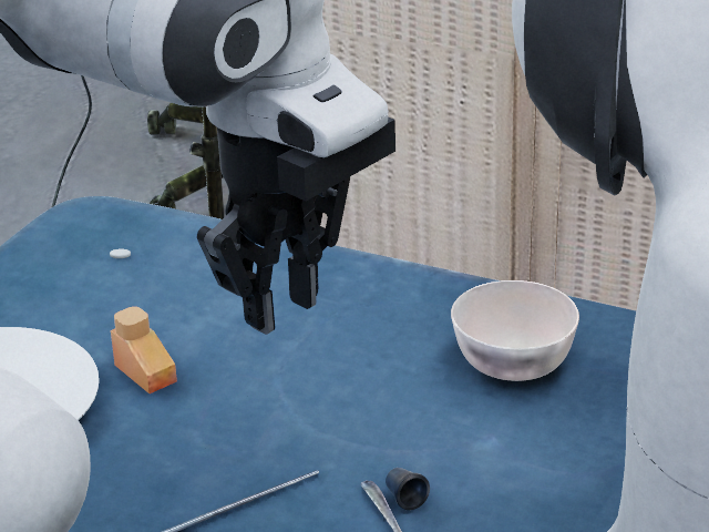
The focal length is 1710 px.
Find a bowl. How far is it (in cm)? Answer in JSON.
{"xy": [505, 313], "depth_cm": 163.5}
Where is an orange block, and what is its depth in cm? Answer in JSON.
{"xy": [139, 350], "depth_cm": 158.2}
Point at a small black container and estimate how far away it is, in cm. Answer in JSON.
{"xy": [411, 494], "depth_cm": 143.7}
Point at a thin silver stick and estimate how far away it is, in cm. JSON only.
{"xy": [196, 521], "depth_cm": 141.8}
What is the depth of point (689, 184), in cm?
60.3
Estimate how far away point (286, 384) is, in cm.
158.9
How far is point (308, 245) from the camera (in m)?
1.265
